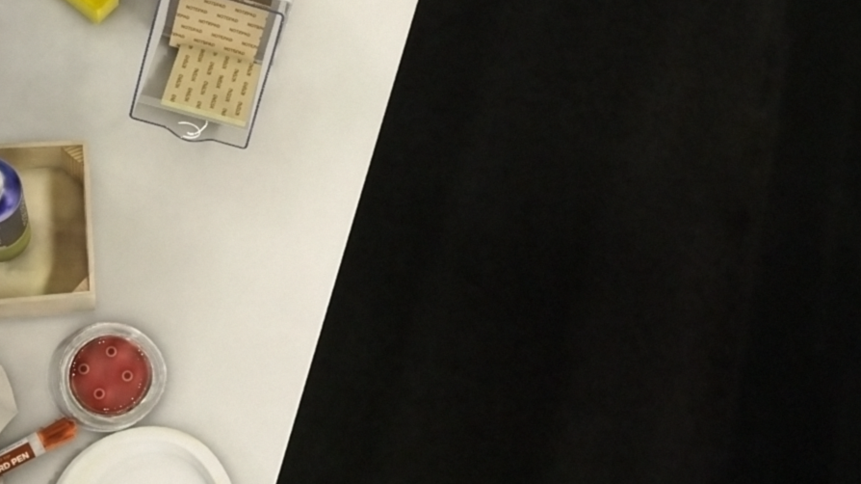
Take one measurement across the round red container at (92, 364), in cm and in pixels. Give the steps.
Real span: about 9.4 cm
Edges: (65, 337), (144, 416)
Span in the image = sqrt((144 - 65)^2 + (416 - 337)^2) = 112 px
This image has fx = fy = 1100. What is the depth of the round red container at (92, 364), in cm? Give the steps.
Depth = focal length * real span / span in the image = 1100 * 9.4 / 112 = 92.3 cm
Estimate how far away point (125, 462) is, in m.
0.895
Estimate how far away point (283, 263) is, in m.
0.984
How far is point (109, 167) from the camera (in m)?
0.971
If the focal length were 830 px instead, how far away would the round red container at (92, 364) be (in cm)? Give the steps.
Depth = focal length * real span / span in the image = 830 * 9.4 / 112 = 69.7 cm
